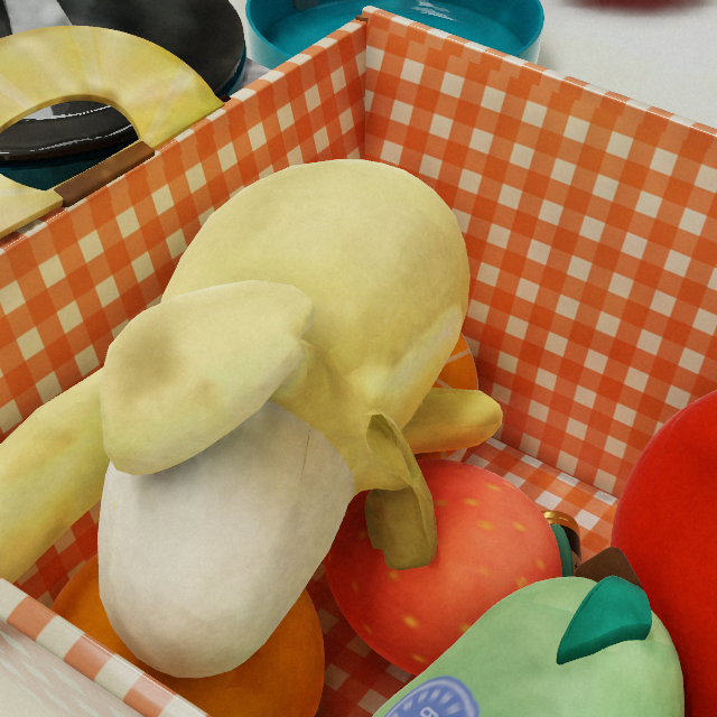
Depth to the surface at (282, 193), please.
Answer: 23.8 cm
Does the gap between the lens and the yellow plush toy near (235, 356) exceed 9.8 cm? Write 1 for yes and 0 for no.
Answer: 1
When you look at this picture and think about how far things are from the camera, which would you say is nearer, the surface at (524, 233) or the surface at (94, 410)?
Answer: The surface at (94, 410)
Range to the surface at (303, 38)?
Answer: 50.4 cm
What depth does the camera see the surface at (180, 319) at?
Answer: 19.4 cm
Check which of the surface at (313, 148) and the surface at (493, 713) is farther from the camera.
Answer: The surface at (313, 148)
